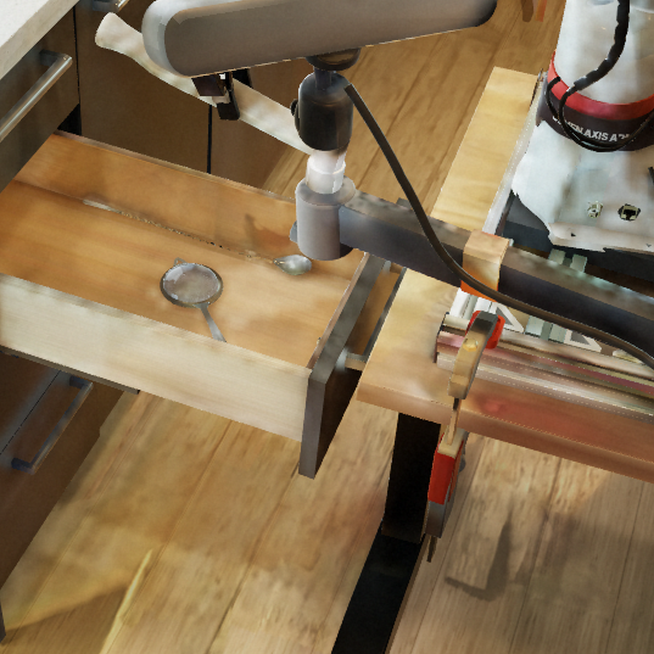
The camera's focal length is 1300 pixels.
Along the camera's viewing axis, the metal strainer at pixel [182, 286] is 1.5 m out.
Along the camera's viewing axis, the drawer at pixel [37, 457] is 1.7 m out.
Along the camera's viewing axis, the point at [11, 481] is 1.7 m out.
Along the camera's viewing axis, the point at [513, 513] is 2.1 m out.
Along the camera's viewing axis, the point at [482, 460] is 2.2 m out.
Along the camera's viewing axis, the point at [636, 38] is 1.2 m out.
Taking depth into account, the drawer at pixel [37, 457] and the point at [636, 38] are 1.0 m apart.
